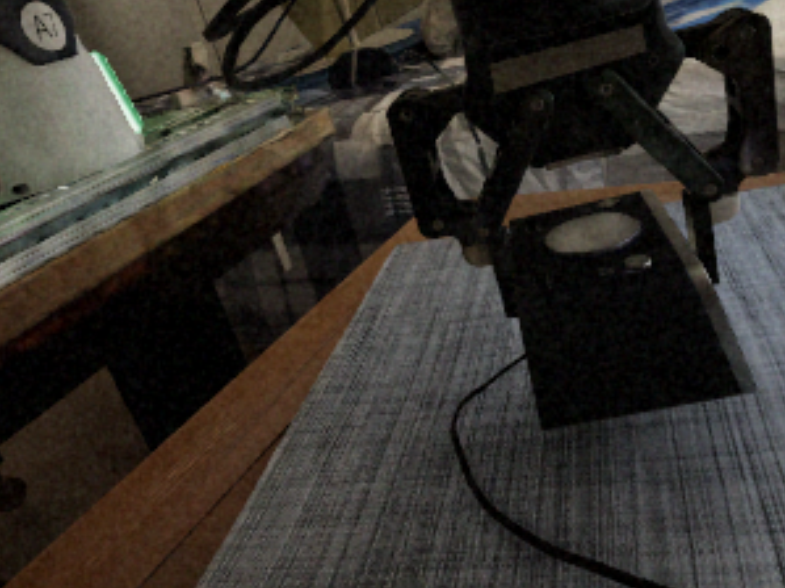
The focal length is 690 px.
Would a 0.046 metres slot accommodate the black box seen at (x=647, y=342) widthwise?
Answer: No.
